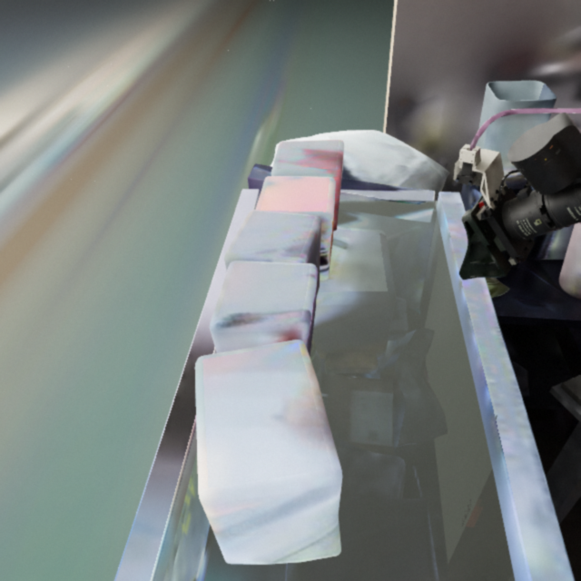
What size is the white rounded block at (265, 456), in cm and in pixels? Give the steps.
True size ≈ 21.3 cm
Edges: (247, 348), (283, 557)
Apparent size = √((283 − 247)² + (557 − 348)²) = 212 px
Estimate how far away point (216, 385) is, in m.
0.497
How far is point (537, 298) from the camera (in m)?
1.291
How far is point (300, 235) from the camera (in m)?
0.686
